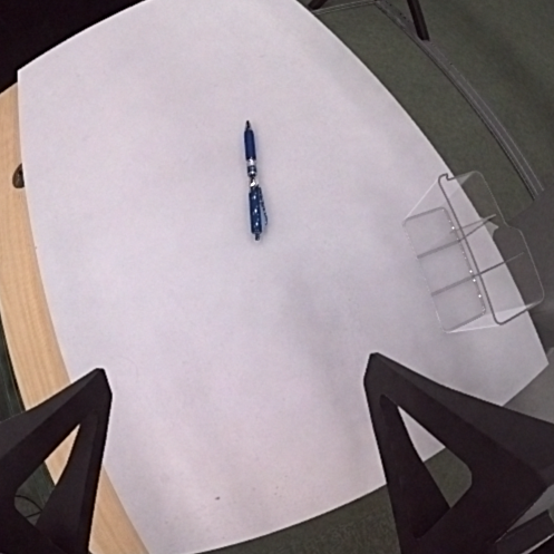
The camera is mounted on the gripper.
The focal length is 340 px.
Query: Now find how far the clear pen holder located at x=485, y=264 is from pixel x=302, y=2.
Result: Somewhere around 160.3 centimeters.
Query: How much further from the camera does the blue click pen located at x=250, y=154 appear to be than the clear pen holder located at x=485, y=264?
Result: Roughly 5.0 centimeters.
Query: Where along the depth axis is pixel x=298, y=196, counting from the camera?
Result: It's 35.7 centimeters away.
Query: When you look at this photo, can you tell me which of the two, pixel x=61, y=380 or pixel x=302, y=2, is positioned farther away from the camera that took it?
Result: Pixel x=302, y=2 is the farther one.
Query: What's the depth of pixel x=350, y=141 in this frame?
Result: It's 37.1 centimeters away.
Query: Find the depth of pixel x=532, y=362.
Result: Maybe 31.5 centimeters.
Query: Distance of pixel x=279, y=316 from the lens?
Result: 33.2 centimeters, roughly.
